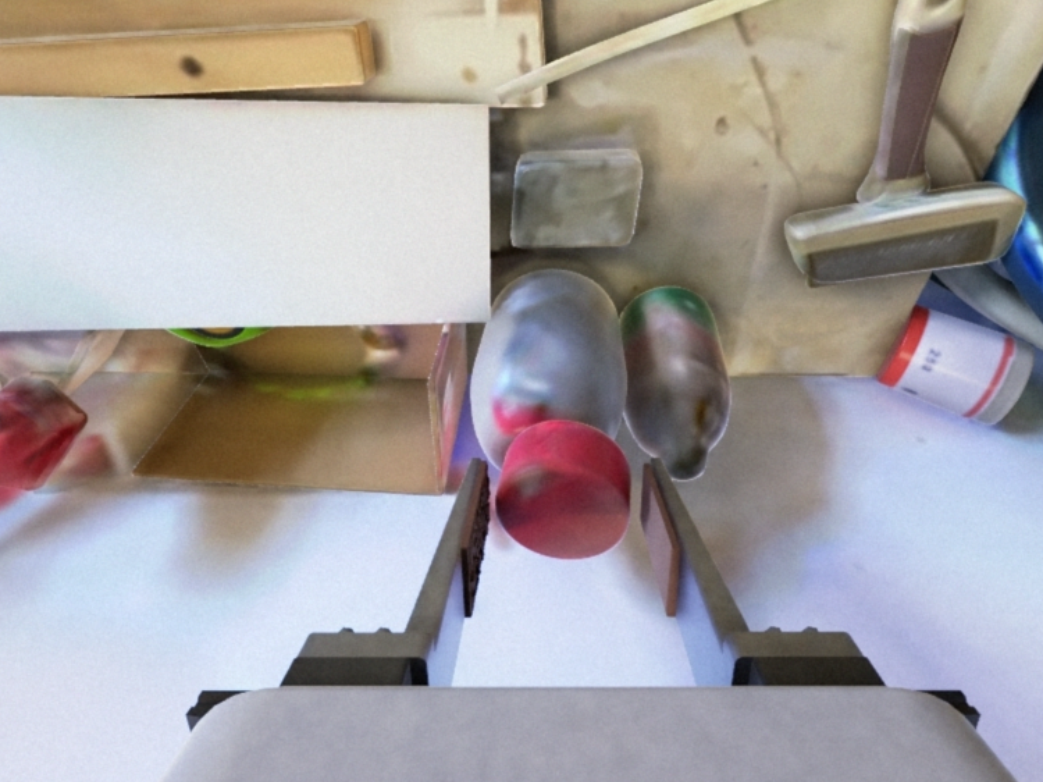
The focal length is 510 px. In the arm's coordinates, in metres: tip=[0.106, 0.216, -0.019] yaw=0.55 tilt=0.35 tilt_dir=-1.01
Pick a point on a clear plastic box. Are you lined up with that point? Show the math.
Clear plastic box: pixel (552, 216)
Going straight down, the gripper lands at: (564, 472)
Gap right in the image ≈ -0.004 m
Gap up in the image ≈ 0.061 m
Image right, in the arm's axes = (cos(yaw), sin(yaw)) = (cos(0.55), sin(0.55)) = (0.853, 0.523)
Image up, in the arm's axes = (-sin(yaw), cos(yaw)) = (-0.523, 0.853)
Move = gap right * image right + gap up * image up = -0.004 * (0.853, 0.523) + 0.061 * (-0.523, 0.853) = (-0.035, 0.050) m
Goal = tip + move = (0.106, 0.216) + (-0.035, 0.050) = (0.071, 0.266) m
Distance to move = sqrt((-0.035)^2 + 0.050^2) = 0.061 m
Lined up (within 0.02 m)? 0.061 >= 0.02, so no
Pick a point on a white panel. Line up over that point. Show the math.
White panel: pixel (118, 216)
Going straight down, the gripper lands at: (564, 472)
Gap right in the image ≈ -0.186 m
Gap up in the image ≈ 0.073 m
Image right, in the arm's axes = (cos(yaw), sin(yaw)) = (cos(0.55), sin(0.55)) = (0.853, 0.523)
Image up, in the arm's axes = (-sin(yaw), cos(yaw)) = (-0.523, 0.853)
Move = gap right * image right + gap up * image up = -0.186 * (0.853, 0.523) + 0.073 * (-0.523, 0.853) = (-0.197, -0.035) m
Goal = tip + move = (0.106, 0.216) + (-0.197, -0.035) = (-0.091, 0.181) m
Distance to move = sqrt((-0.197)^2 + (-0.035)^2) = 0.200 m
Already lined up (within 0.02 m)? 0.200 >= 0.02, so no
